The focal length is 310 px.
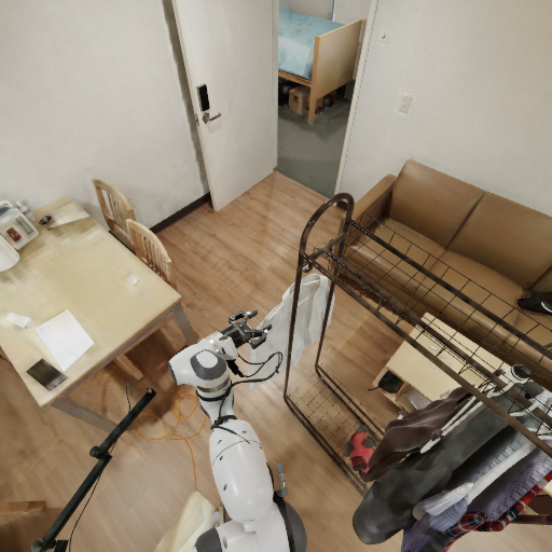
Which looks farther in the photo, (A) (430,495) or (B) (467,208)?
(B) (467,208)

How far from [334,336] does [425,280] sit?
76.9cm

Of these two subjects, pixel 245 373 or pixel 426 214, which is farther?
pixel 426 214

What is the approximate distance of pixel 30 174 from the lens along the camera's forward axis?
2.002 m

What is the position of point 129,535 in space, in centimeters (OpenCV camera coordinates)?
(-79.1, 140.3, 167.8)

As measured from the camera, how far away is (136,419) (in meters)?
2.030

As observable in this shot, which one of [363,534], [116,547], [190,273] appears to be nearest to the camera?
[363,534]

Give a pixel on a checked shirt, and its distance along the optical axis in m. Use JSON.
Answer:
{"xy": [475, 487], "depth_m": 0.725}

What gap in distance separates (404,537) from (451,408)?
1.467 feet

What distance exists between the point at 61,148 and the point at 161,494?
2.254 metres

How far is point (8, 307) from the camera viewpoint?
5.376 feet

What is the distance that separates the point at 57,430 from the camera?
6.526 feet

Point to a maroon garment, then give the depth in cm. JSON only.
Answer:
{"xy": [394, 450], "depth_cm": 122.1}

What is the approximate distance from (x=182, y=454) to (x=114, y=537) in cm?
49.0

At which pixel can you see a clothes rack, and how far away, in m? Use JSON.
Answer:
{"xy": [494, 406], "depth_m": 0.648}

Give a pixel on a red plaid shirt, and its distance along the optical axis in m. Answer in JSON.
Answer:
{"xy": [467, 523], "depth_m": 0.711}

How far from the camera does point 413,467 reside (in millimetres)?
969

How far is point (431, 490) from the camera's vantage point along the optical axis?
77.1 centimetres

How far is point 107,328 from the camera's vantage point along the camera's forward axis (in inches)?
61.73

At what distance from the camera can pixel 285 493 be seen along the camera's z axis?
0.603 meters

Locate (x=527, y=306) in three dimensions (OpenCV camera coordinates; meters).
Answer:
(1.624, 0.198, 2.001)
